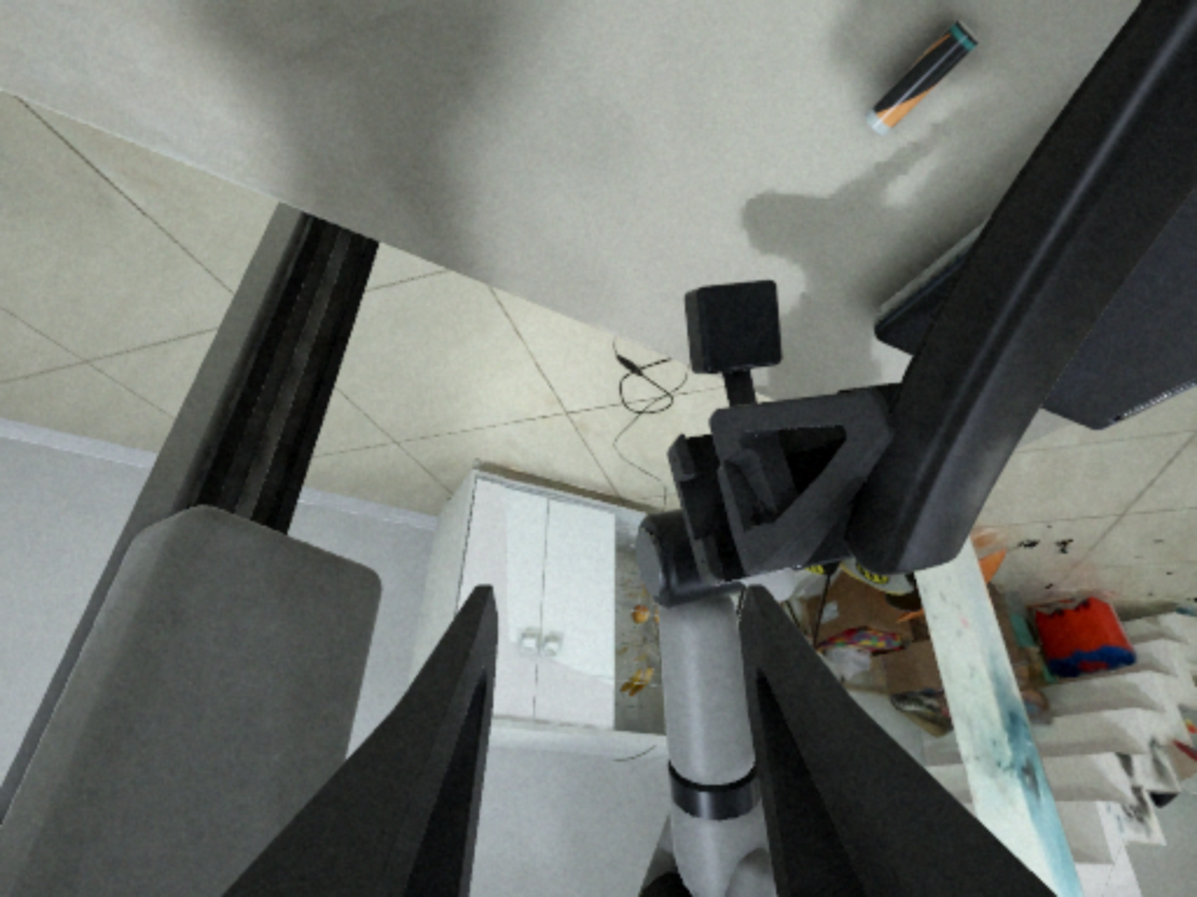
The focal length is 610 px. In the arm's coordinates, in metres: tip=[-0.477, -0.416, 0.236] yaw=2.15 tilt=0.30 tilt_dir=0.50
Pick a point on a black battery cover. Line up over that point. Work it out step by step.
Black battery cover: at (1057, 209)
Where the gripper would land: (622, 4)
Error right in the picture ~ 0.087 m
Error up in the picture ~ 0.043 m (as if seen from straight overhead; perspective puts the point's pixel below the landing spot)
Picture right, in the arm's axes = (cos(yaw), sin(yaw)) = (cos(2.15), sin(2.15)) = (-0.547, 0.837)
Picture up, in the arm's axes = (-sin(yaw), cos(yaw)) = (-0.837, -0.547)
Move = error right * picture right + error up * picture up = 0.087 * (-0.547, 0.837) + 0.043 * (-0.837, -0.547) = (-0.084, 0.049) m
Goal = tip + move = (-0.477, -0.416) + (-0.084, 0.049) = (-0.561, -0.367) m
Distance to move = sqrt((-0.084)**2 + 0.049**2) = 0.097 m
Lined up to begin with (within 0.02 m)? 0.097 >= 0.02, so no
